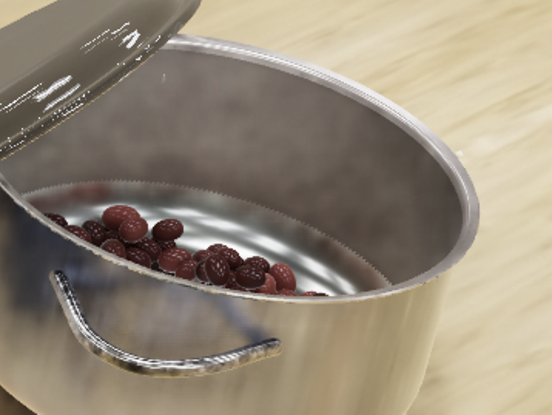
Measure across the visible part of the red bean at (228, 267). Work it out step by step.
Physical size ≈ 1.7 cm
Endpoints: (202, 260), (266, 279)
Size in the image = sqrt((266 - 202)^2 + (279 - 260)^2) = 67 px
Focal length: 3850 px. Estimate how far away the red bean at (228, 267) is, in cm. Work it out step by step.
Distance from the camera = focal length * physical size / size in the image = 3850 * 1.7 / 67 = 97.7 cm
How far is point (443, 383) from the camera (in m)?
0.93
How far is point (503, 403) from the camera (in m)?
0.93
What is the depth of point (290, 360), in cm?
85.4
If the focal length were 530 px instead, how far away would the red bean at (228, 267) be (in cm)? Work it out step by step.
Distance from the camera = focal length * physical size / size in the image = 530 * 1.7 / 67 = 13.4 cm
